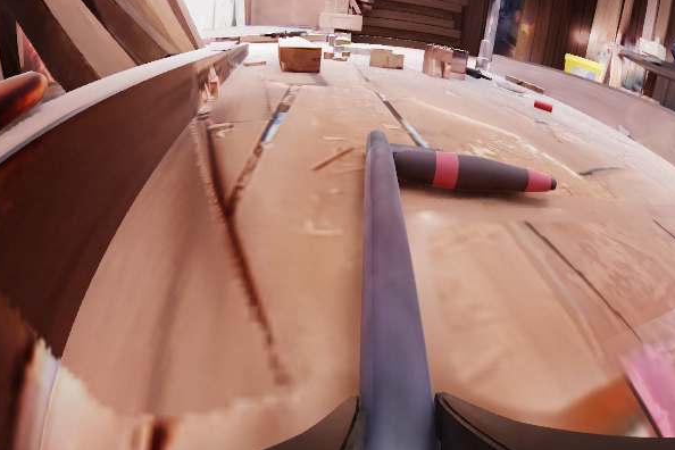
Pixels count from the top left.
Getting the fingertips onto the screwdriver handle near <424, 171> requires moving 1.3 inches to the right, 3.3 inches up and 5.8 inches forward.
Getting the fingertips onto the wooden tool handle near <34, 88> requires moving 9.0 inches to the left, 5.2 inches up and 1.4 inches forward.
